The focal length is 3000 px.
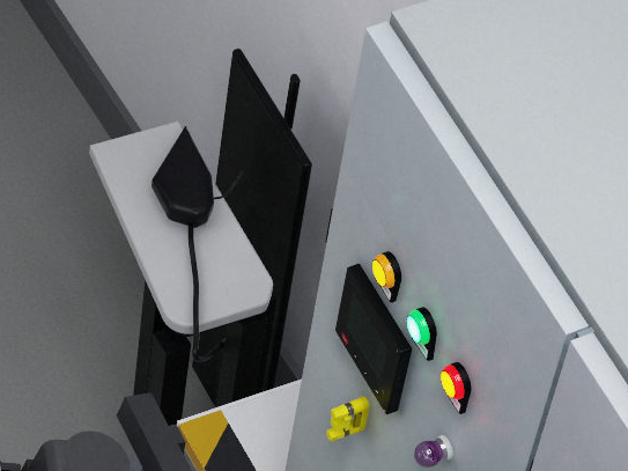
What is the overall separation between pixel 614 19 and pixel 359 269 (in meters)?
0.33

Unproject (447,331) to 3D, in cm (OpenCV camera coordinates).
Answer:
(10.9, 7.8, 245.1)

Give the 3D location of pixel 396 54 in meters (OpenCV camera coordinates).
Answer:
(0.065, -0.143, 2.390)

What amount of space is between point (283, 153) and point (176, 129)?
0.13 meters

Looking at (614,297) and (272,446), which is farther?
(272,446)

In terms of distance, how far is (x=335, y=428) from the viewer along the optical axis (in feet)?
8.77

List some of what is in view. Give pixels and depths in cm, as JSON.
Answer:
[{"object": "black electronic gadget", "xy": [189, 178], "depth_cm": 342.8}]

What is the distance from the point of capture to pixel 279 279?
11.915 feet

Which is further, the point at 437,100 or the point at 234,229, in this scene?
the point at 234,229

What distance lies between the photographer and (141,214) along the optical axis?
3429 millimetres

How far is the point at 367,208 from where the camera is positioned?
99.34 inches

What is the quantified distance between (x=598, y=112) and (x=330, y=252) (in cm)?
36.2

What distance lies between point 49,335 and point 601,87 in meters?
1.81

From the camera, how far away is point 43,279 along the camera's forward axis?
4120mm

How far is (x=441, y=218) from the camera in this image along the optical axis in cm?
238.8

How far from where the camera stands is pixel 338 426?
2.67 m

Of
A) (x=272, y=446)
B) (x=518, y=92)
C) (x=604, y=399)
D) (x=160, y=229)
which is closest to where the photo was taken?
(x=604, y=399)

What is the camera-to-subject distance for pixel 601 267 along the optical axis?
89.35 inches
